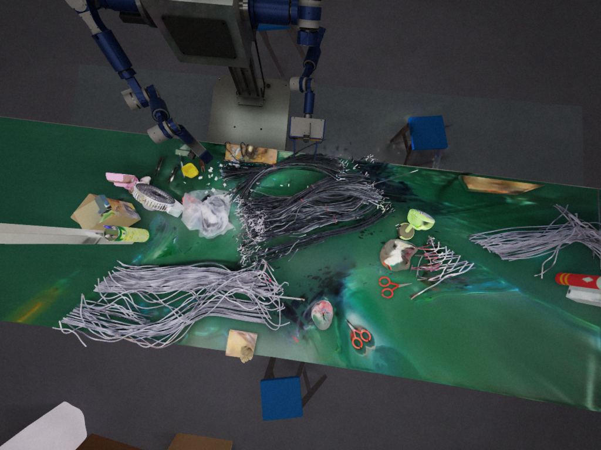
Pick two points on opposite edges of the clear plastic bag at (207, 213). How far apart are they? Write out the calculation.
Real span ≈ 24.2 cm
Opposite edges: (207, 189), (207, 238)
Span in the image = 238 - 189 = 49 px
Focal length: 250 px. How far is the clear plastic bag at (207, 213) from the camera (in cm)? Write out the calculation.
Depth = focal length * real span / span in the image = 250 * 24.2 / 49 = 123.5 cm
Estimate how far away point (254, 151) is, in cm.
125.3
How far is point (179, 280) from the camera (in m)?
1.18
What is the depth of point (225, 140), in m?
1.67
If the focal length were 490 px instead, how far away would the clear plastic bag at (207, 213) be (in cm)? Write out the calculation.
Depth = focal length * real span / span in the image = 490 * 24.2 / 49 = 242.0 cm
